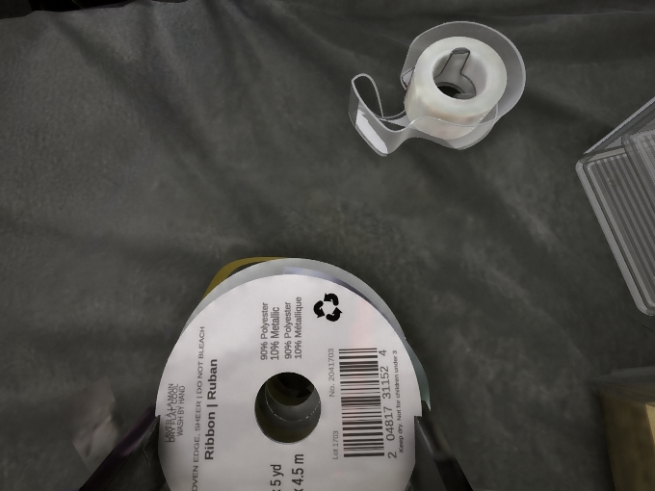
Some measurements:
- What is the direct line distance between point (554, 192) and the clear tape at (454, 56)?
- Roughly 8.6 cm in a straight line.
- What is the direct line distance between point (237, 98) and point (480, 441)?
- Roughly 20.9 cm in a straight line.
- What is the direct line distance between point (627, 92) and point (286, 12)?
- Roughly 19.8 cm in a straight line.
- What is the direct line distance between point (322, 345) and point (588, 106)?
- Roughly 19.1 cm in a straight line.
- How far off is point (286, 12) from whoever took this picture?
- Its depth is about 16.8 cm.
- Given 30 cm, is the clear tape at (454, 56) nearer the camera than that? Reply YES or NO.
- YES
